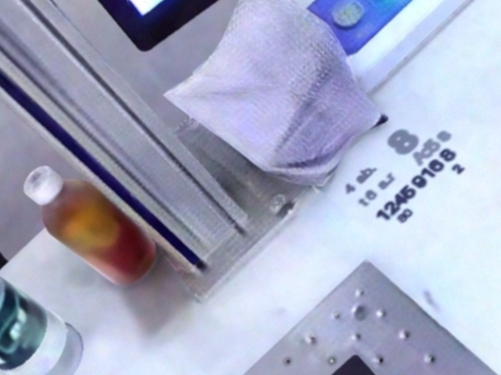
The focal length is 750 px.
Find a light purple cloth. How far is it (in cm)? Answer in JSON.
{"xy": [262, 83], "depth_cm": 64.0}
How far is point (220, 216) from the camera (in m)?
0.637
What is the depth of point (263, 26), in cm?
65.1
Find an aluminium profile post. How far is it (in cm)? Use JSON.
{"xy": [94, 111], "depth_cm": 52.8}
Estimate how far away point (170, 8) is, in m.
0.522
